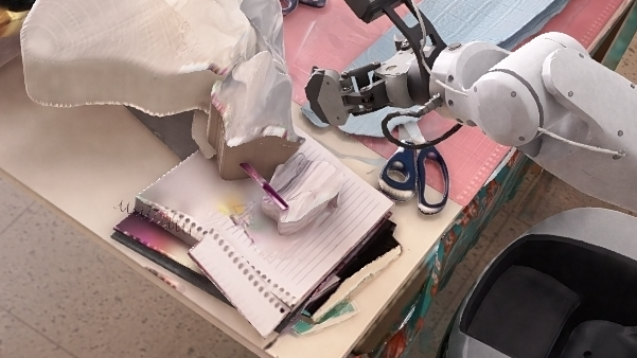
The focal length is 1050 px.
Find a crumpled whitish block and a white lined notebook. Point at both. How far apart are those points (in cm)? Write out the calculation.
Crumpled whitish block: pixel (288, 181), depth ≈ 122.0 cm
White lined notebook: pixel (206, 234), depth ≈ 117.0 cm
Gap across the image ≈ 11.2 cm
Depth gap = 122.0 − 117.0 = 5.0 cm
Total distance = √(gap across the image² + depth gap²) = √(11.2² + 5.0²) = 12.3 cm
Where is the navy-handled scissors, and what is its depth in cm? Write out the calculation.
Position in the image: (395, 191)
Edge pixels: (388, 159), (449, 191)
Size in the image = √((449 − 388)² + (191 − 159)²) = 69 px
Actual size ≈ 8.5 cm
Distance from the camera = focal length × actual size / size in the image = 1050 × 8.5 / 69 = 129.3 cm
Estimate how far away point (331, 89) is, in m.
1.07
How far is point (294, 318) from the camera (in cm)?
117.9
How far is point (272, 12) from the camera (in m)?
1.28
